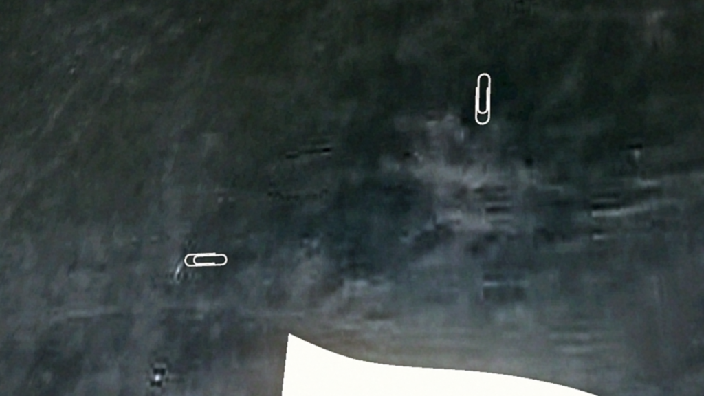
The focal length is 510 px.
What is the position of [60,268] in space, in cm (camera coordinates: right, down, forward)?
(-19.2, 4.6, 33.5)

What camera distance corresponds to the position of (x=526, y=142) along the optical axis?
0.883 ft

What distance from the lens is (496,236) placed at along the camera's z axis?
0.878ft

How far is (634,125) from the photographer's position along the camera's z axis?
10.11 inches

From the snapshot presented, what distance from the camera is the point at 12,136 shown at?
35.8 centimetres

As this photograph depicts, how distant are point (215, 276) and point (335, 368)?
9.1 cm

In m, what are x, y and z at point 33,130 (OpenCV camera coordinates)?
(-0.222, -0.047, 0.354)

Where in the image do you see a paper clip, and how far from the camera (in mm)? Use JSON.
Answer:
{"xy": [489, 89], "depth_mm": 274}

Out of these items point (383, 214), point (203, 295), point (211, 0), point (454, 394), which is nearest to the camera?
point (454, 394)

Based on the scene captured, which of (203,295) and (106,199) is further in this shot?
(106,199)

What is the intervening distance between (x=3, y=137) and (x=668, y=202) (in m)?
0.42

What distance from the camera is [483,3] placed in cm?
28.3

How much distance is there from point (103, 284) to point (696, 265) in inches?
13.17

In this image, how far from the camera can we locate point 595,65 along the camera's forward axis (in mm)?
265

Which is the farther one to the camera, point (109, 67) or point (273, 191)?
point (109, 67)

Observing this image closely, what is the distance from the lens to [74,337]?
0.33m

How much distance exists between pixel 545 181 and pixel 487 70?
6.8 cm

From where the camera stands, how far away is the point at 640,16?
0.859 ft
